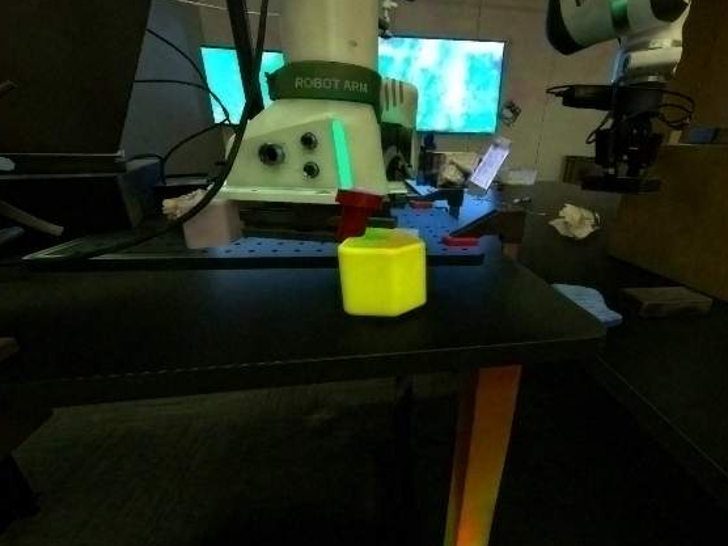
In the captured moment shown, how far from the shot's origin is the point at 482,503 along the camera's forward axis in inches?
12.02

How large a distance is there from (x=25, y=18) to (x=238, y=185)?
0.236 metres

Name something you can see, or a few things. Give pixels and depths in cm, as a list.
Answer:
- emergency stop box (379,258): 21.6 cm
- tilted rectangular panel (498,159): 134.9 cm
- white cloth (583,227): 83.0 cm

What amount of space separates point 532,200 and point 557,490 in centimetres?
118.8

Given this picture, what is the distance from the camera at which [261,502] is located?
3.182 ft

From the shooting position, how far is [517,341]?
199 millimetres

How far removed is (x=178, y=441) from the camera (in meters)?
1.196

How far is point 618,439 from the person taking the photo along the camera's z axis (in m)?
1.004

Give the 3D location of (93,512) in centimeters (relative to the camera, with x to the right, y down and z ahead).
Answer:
(-74.0, 67.3, 100.5)

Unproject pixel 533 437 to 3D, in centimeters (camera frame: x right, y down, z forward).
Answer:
(62.6, 59.9, 104.9)

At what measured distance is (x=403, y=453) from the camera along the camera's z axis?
3.131ft

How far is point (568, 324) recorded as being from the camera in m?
0.214

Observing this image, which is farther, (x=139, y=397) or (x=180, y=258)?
(x=180, y=258)

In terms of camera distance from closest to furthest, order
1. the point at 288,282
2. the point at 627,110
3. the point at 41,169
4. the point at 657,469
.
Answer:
the point at 288,282, the point at 41,169, the point at 627,110, the point at 657,469

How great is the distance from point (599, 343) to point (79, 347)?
1.126ft

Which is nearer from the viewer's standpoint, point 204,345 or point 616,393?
point 204,345

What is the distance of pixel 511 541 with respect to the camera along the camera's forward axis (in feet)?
2.582

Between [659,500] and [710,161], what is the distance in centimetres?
99.1
